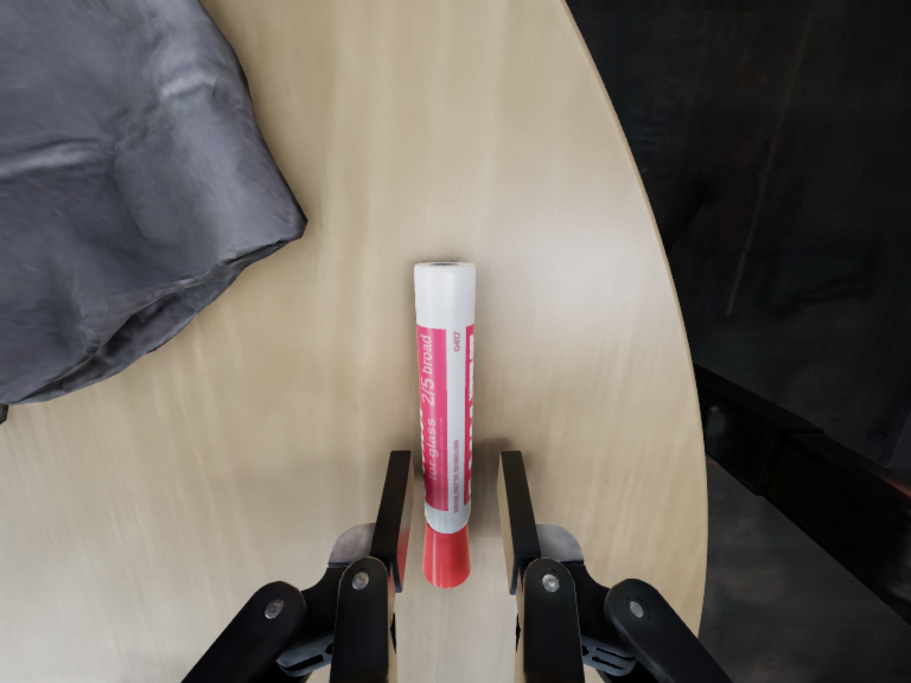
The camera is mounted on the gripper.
Robot, is the surface at (333,127) under 8 cm from your finger tips? Yes or no?
no

Is the separation between the surface at (411,70) and the tool tip below 7.1 cm? Yes or no?
no

sideways move needed to align with the surface at (262,84)? (in centimeters) Use a full sentence.
The lateral shift required before the jaws line up with the surface at (262,84) is 5.5 cm to the left.

How much farther forward along the tool axis is the surface at (262,84) than the fingertips? (in centimeters) Use a full sentence.
Ignoring sideways offset, the surface at (262,84) is ahead of the fingertips along the approach axis by 3.4 cm.

Is the surface at (262,84) higher or lower than the gripper's aim point in the wrist camera, and by what distance? (in centimeters) Use a full sentence.
In the wrist camera image, the vertical offset of the surface at (262,84) from the gripper's pointing line is 11.9 cm up.

